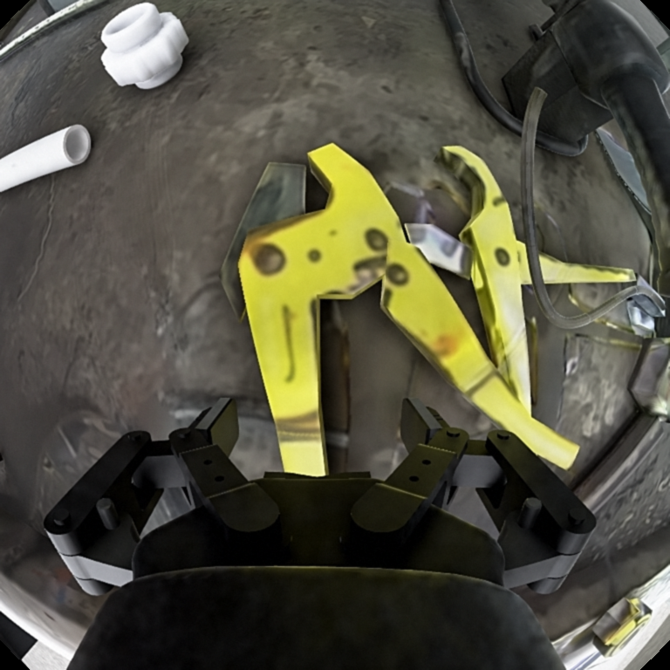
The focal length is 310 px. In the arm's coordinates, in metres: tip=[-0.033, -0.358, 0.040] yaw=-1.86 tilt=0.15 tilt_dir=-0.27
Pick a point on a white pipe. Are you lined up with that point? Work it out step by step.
White pipe: pixel (51, 159)
Where the gripper would land: (319, 407)
Error right in the image ≈ -0.202 m
Error up in the image ≈ 0.168 m
Image right, in the arm's axes = (cos(yaw), sin(yaw)) = (cos(-1.86), sin(-1.86)) = (-0.285, -0.958)
Image up, in the arm's axes = (-sin(yaw), cos(yaw)) = (0.958, -0.285)
Move = error right · image right + error up · image up = -0.202 · (-0.285, -0.958) + 0.168 · (0.958, -0.285) = (0.219, 0.146) m
New position = tip + move = (-0.033, -0.358) + (0.219, 0.146) = (0.186, -0.212) m
Length of the move = √(0.219² + 0.146²) = 0.263 m
Lined up (within 0.02 m)? 0.263 ≥ 0.02, so no
